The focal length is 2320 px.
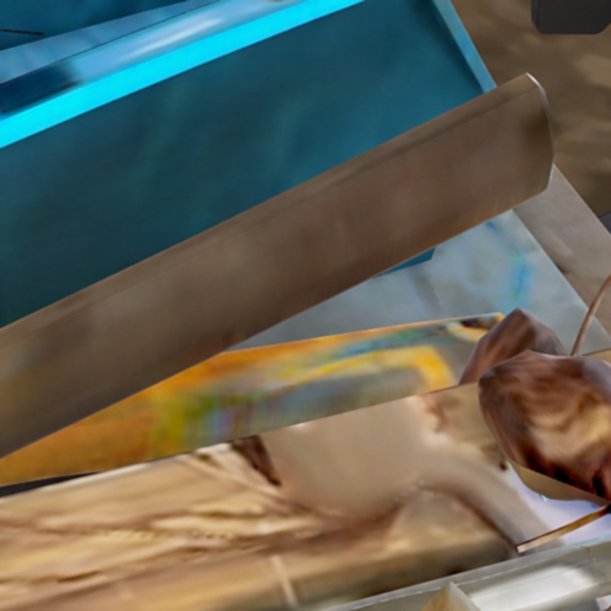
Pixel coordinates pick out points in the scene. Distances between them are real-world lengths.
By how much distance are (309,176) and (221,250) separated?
10.8cm

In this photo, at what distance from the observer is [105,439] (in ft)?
1.739

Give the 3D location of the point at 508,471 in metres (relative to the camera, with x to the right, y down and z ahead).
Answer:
(0.038, 0.031, 0.434)

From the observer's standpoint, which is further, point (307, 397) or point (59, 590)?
point (307, 397)

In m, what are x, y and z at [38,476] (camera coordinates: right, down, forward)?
(-0.061, 0.039, 0.530)

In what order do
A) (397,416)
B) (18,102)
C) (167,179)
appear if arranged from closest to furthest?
(397,416), (18,102), (167,179)

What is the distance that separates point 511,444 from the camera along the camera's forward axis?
1.379 feet

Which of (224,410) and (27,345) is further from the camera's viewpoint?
(224,410)

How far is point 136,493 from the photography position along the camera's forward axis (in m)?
0.419

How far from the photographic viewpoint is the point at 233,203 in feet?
1.826

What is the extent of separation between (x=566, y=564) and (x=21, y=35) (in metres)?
0.304

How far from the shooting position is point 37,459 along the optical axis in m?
0.526

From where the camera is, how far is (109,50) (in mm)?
490

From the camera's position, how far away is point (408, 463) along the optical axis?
17.00 inches

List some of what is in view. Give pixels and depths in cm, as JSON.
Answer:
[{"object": "long narrow bar", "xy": [474, 170], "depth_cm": 47.0}]

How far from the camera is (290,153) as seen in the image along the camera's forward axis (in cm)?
55.4

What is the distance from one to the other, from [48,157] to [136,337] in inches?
2.58

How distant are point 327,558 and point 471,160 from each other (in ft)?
0.317
